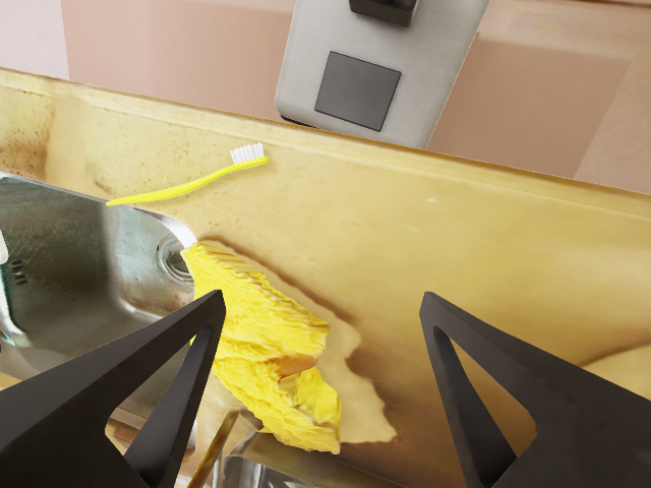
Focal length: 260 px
the spot at pixel x=541, y=465 distance from lens (cm) = 5.5
the yellow toothbrush at x=240, y=162 depth (cm) = 20.5
estimated depth of the yellow towel at x=264, y=355 (cm) = 24.0
